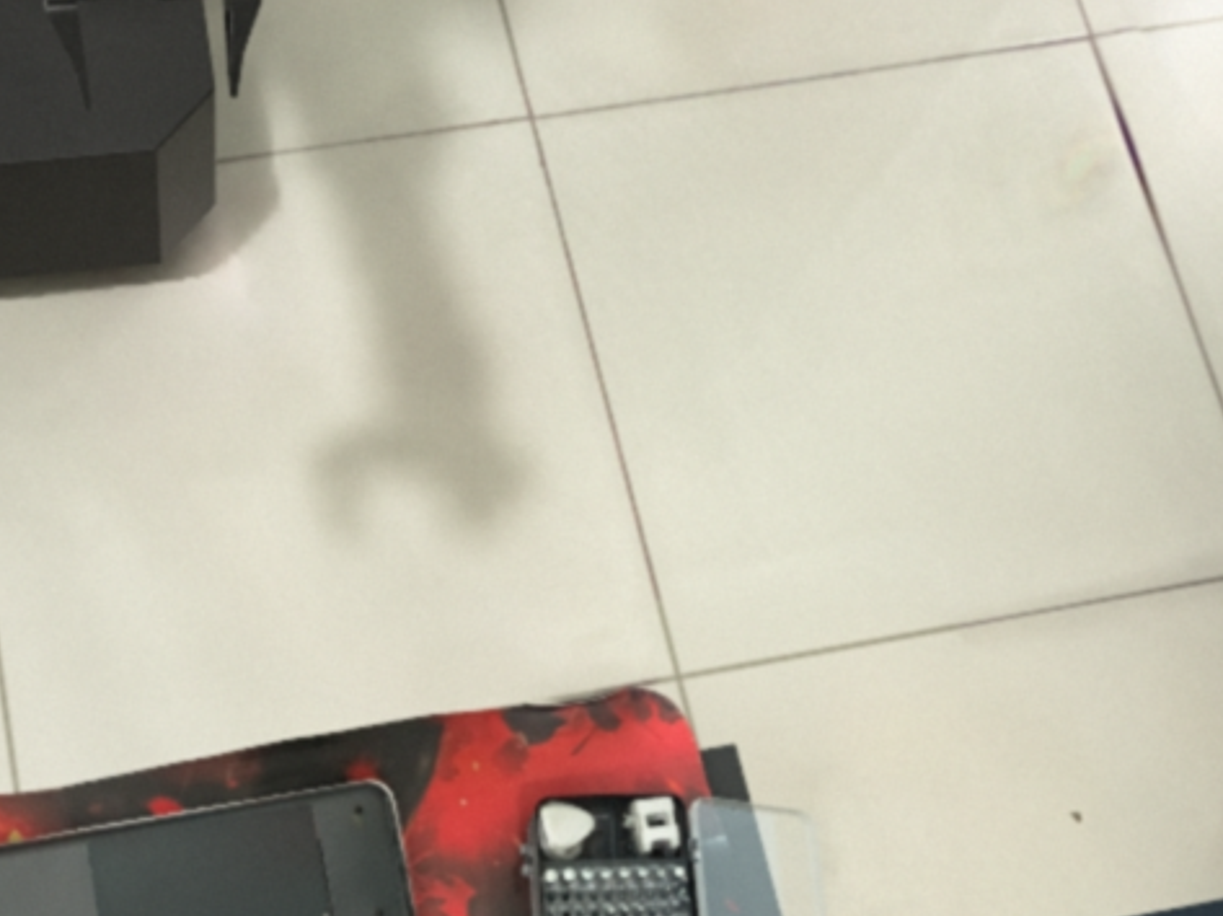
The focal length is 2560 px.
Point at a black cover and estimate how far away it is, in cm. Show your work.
Location: (192, 881)
Edge pixels: (95, 906), (322, 865)
Apparent size = √((322 - 95)² + (906 - 865)²) = 231 px
Real size ≈ 13.4 cm
Depth = focal length × real size / apparent size = 2560 × 13.4 / 231 = 148.5 cm
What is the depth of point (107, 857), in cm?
150.1
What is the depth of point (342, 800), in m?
1.531
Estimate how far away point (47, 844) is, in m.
1.505
